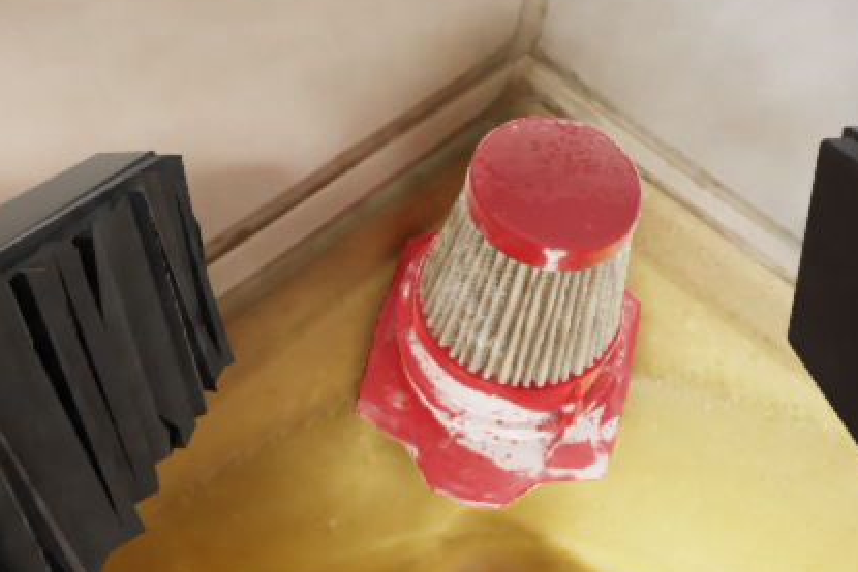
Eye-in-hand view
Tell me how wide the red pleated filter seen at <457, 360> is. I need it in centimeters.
9.8 centimeters.
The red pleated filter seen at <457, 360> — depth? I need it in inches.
8.6 inches.
